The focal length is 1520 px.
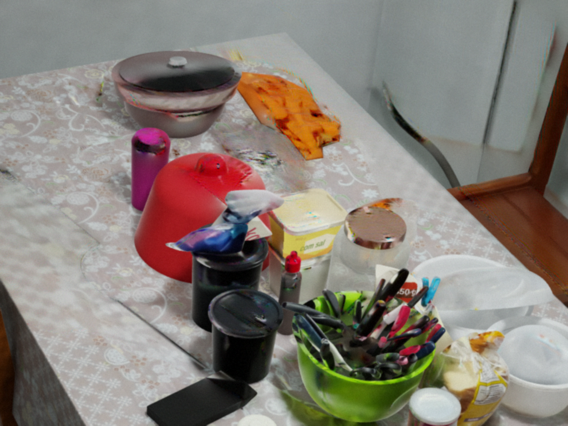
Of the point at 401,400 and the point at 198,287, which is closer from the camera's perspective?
the point at 401,400

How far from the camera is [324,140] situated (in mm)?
3101

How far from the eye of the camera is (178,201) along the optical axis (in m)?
2.642

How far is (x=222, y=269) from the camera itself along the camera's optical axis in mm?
2475

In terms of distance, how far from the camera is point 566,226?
3491 millimetres

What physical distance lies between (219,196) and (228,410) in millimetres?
423

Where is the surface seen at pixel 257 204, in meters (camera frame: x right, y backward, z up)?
(-0.042, -2.443, 0.014)

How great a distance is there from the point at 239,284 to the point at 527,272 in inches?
18.91

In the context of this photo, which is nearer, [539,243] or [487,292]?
[487,292]

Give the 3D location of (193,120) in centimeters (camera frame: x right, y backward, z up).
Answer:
(-18.0, -302.5, 18.5)

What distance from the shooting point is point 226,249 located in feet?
8.154

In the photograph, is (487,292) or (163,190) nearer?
(487,292)

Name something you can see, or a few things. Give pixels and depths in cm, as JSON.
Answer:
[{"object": "pot", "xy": [192, 84], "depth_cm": 298.9}, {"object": "plastic bags", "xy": [234, 215], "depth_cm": 245.9}]

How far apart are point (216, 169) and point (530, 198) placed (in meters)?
1.145

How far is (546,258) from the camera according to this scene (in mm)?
3380

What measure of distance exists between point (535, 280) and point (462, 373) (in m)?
0.263

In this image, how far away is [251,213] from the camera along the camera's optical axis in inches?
96.59

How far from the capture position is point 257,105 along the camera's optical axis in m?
3.186
